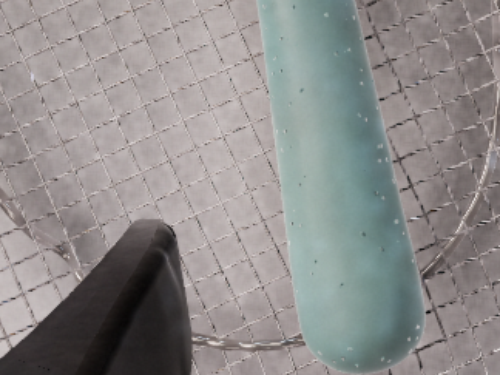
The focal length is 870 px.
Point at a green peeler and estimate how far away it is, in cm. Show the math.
Position in the image: (351, 176)
Opposite edges: (274, 137), (382, 119)
Span in pixels = √((382 − 274)² + (137 − 119)²) = 109 px
Real span ≈ 2.0 cm
Depth = focal length × real span / span in pixels = 870 × 2.0 / 109 = 16.0 cm
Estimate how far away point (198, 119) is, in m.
0.19
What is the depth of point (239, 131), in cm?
19.2
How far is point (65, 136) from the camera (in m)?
0.19
